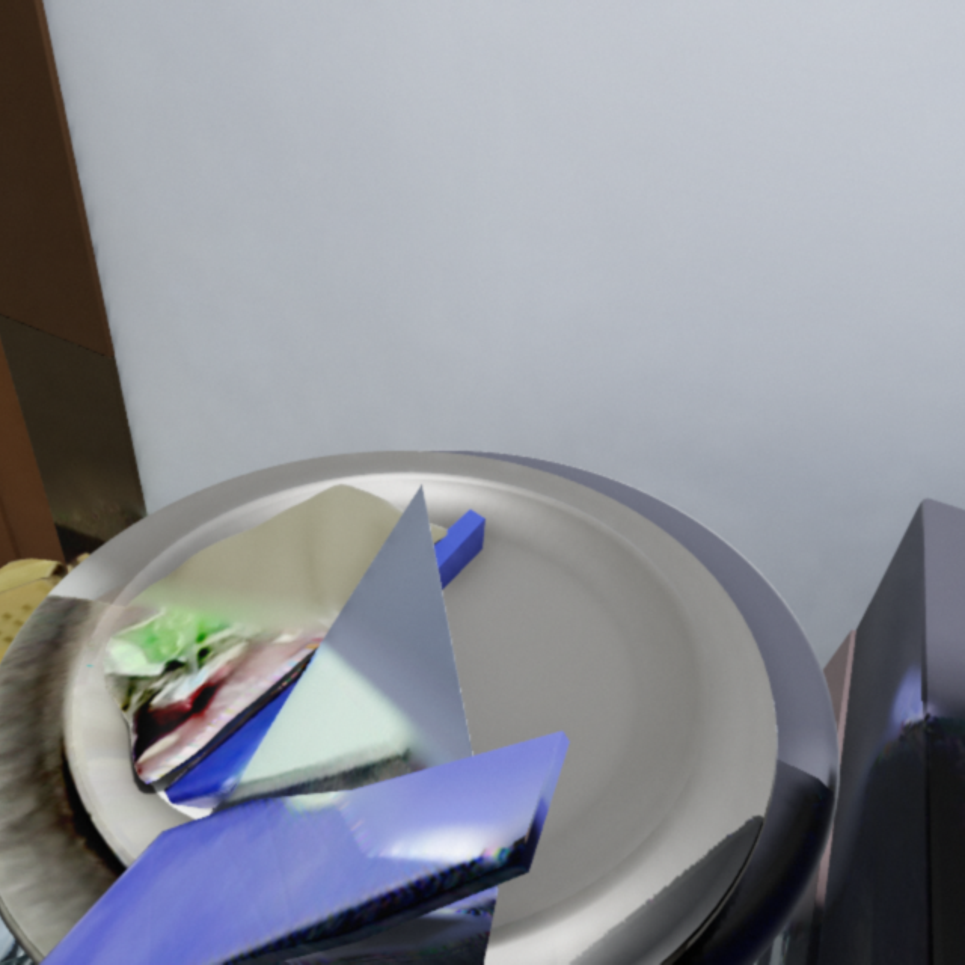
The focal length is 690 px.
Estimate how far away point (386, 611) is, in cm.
20.3
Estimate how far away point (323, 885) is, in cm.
11.5
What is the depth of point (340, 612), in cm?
22.7
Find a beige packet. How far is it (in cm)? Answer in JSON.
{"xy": [284, 609], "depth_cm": 22.7}
